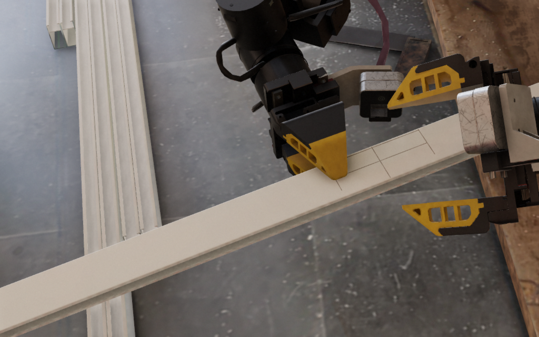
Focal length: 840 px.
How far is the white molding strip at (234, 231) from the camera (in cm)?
73.7
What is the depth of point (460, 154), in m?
0.770
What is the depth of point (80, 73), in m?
1.069
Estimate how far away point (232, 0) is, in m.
0.766
